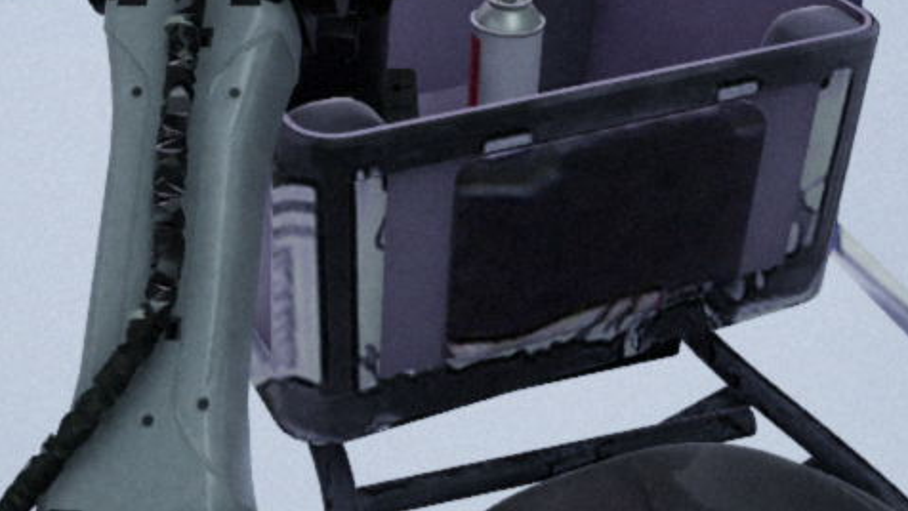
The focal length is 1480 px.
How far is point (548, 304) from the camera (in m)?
0.839
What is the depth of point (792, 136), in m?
0.904
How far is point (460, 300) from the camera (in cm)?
81.3
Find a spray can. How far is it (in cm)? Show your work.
Position in the image: (508, 40)
Endpoints: (471, 40), (541, 44)
Size in the image = sqrt((541 - 471)**2 + (44 - 40)**2) = 70 px
True size ~ 4.9 cm
Distance = focal length * true size / size in the image = 1480 * 4.9 / 70 = 103.6 cm
